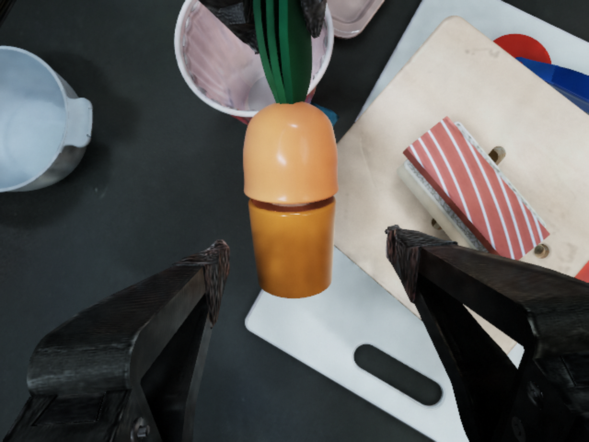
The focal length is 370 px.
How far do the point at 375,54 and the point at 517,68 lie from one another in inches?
5.82

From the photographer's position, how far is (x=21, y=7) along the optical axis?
1.178ft

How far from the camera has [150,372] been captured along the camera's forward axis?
10.8 cm

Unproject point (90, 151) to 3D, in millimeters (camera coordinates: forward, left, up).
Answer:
(348, 193, 66)

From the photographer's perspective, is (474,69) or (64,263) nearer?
(474,69)

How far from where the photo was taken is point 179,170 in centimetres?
34.1

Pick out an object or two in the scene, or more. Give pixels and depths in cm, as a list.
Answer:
- toy salmon slice (481, 217): 17.7 cm

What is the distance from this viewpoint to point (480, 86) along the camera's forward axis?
0.21 m

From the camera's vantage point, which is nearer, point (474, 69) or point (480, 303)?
point (480, 303)

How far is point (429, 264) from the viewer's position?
11.4 centimetres

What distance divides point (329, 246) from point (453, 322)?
0.06 meters

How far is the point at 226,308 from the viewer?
0.33 metres

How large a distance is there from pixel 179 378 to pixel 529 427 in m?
0.09

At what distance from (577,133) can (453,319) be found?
164 mm

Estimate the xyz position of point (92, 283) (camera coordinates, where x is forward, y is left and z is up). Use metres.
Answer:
(0.342, 0.188, -0.058)

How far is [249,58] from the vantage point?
31.8cm

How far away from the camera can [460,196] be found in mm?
178

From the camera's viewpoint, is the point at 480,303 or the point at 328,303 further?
the point at 328,303
